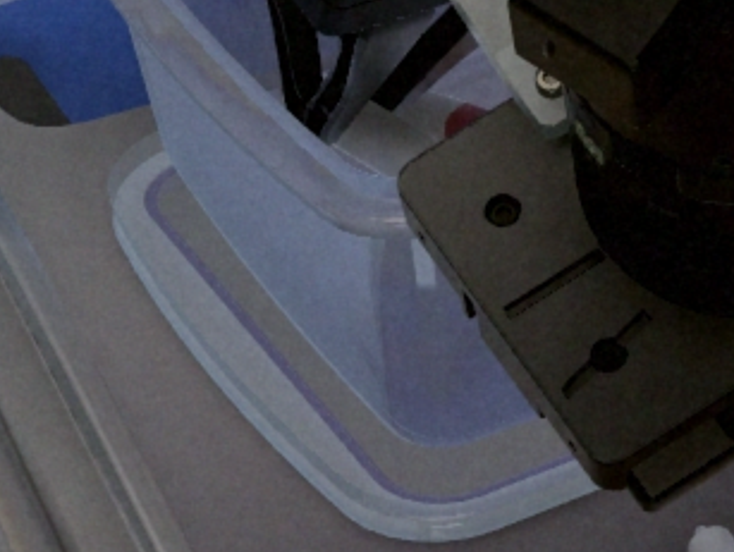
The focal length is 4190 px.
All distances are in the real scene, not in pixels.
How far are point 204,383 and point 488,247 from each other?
308 mm

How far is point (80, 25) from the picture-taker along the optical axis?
1.131 m

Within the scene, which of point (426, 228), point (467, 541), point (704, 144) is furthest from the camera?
point (467, 541)

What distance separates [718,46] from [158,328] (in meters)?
0.433

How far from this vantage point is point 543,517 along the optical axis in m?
0.928

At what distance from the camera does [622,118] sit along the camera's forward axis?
58.2 cm

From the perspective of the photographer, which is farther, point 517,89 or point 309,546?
point 309,546

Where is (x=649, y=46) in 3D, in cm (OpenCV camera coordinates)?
(3.8, -3.1, 56.9)

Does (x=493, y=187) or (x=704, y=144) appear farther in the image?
(x=493, y=187)

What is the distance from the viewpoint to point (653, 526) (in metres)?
0.922

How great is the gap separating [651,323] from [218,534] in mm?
280

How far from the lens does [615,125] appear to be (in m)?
0.621

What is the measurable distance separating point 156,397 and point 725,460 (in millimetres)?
306

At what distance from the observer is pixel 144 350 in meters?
0.993

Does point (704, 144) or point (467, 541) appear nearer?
point (704, 144)

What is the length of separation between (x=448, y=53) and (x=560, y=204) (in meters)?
0.288

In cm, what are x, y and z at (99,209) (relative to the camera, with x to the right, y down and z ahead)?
(-6.7, -1.7, 104.2)

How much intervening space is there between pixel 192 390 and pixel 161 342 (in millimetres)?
21

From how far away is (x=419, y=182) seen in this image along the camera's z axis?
68.5cm

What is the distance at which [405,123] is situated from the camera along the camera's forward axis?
0.981 m

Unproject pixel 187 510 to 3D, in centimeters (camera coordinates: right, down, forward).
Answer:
(-4.0, 5.3, 94.2)

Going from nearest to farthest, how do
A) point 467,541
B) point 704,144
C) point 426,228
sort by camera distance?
point 704,144 → point 426,228 → point 467,541

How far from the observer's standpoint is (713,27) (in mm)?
575
